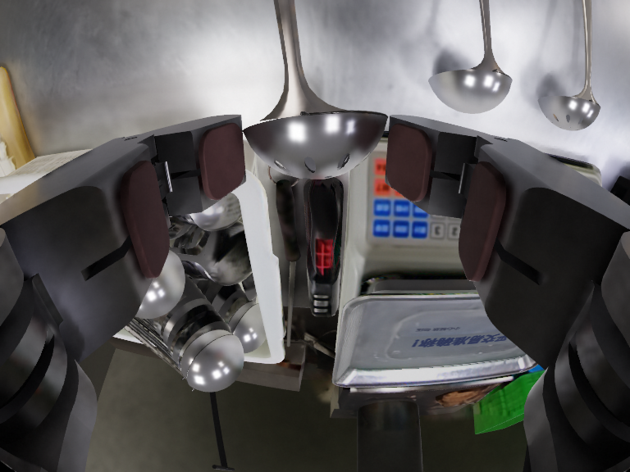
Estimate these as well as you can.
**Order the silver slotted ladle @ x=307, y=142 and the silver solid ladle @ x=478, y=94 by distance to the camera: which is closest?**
The silver slotted ladle

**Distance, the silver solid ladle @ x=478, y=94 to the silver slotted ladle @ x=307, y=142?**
16.4 centimeters

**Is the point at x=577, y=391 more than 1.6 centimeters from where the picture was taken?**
Yep

